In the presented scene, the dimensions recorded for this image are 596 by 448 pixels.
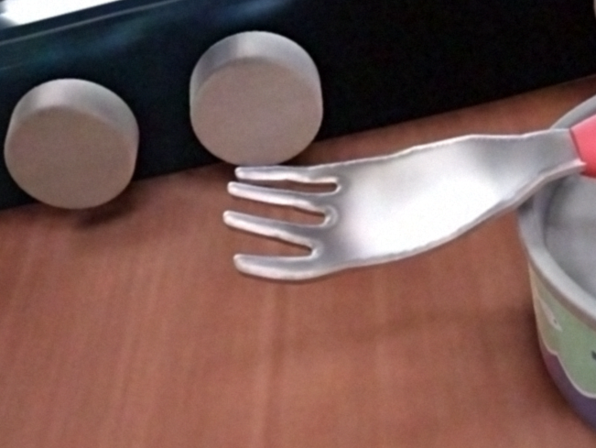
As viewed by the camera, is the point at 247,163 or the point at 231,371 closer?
the point at 231,371

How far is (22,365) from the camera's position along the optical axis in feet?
0.622

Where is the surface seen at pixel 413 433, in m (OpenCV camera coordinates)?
(0.019, 0.035, 0.154)

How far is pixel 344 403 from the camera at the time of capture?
6.39 inches

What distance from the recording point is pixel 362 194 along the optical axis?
0.493 ft

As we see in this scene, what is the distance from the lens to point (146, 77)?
0.206 m

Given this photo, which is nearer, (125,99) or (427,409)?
(427,409)

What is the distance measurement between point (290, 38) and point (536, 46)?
55mm

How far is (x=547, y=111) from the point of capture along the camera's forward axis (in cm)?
20.8

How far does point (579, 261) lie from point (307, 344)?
55 millimetres

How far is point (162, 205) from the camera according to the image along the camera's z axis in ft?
0.715

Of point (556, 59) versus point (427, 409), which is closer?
point (427, 409)

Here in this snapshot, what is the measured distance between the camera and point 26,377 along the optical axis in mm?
187

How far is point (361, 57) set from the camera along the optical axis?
0.204 m

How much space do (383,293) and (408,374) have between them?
0.068 feet

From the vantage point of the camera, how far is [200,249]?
0.665 ft

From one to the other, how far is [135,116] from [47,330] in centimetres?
5.3

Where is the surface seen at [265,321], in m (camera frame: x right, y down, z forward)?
(-0.007, 0.019, 0.182)

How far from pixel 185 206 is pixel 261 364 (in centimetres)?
5.5

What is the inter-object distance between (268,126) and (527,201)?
0.231ft

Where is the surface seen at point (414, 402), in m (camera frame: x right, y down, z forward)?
(0.020, 0.030, 0.159)
